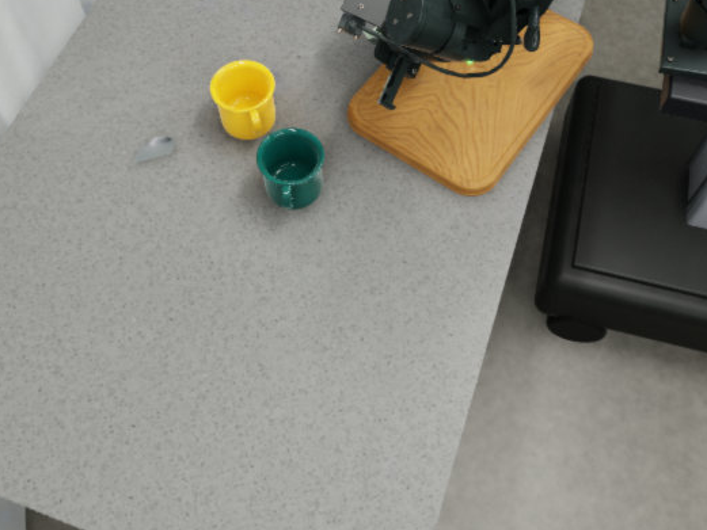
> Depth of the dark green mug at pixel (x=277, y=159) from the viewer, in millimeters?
Roughly 983 mm.
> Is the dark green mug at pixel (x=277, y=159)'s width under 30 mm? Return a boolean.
False
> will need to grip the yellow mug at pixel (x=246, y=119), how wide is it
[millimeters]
Roughly 74 mm.
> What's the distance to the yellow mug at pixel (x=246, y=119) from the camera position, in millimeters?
Roughly 985 mm.
